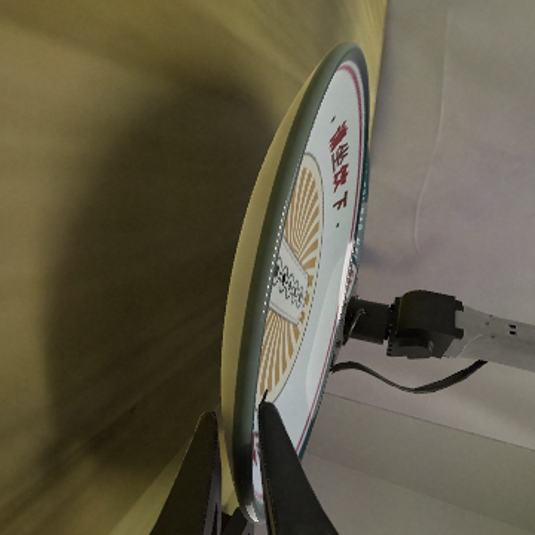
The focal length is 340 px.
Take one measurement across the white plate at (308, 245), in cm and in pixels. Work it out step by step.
Real size: about 12.2 cm
Edges: (243, 513), (337, 44)
Apparent size = sqrt((337 - 243)^2 + (513 - 44)^2) = 478 px
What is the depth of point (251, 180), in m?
0.177
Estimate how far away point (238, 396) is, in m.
0.071
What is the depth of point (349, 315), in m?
0.498
